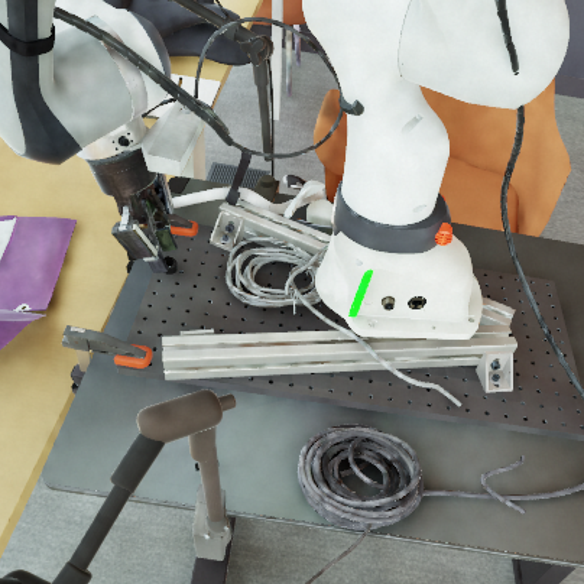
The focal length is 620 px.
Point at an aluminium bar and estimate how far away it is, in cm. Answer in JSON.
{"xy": [214, 351], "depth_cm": 74.7}
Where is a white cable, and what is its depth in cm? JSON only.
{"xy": [223, 192], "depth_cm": 93.4}
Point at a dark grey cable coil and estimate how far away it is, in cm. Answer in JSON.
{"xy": [389, 450], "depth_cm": 72.8}
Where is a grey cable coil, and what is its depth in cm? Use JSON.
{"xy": [246, 281], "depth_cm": 88.1}
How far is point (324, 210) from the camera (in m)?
0.97
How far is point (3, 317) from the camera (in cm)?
87.4
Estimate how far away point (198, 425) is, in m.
0.48
